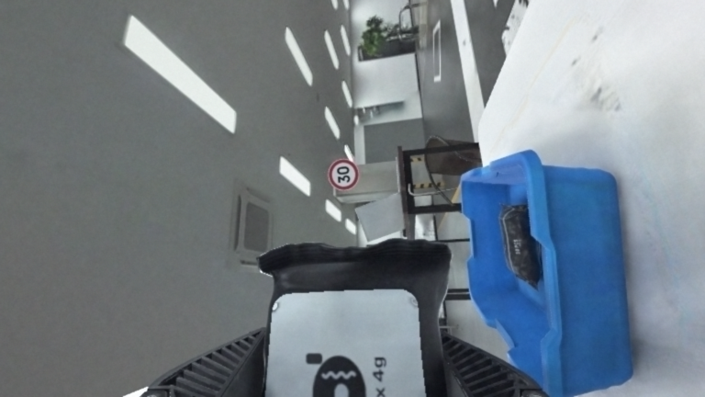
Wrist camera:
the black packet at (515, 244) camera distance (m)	0.413
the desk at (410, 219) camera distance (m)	1.462
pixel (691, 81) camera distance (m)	0.180
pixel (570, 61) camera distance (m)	0.303
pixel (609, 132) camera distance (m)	0.255
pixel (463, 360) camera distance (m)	0.101
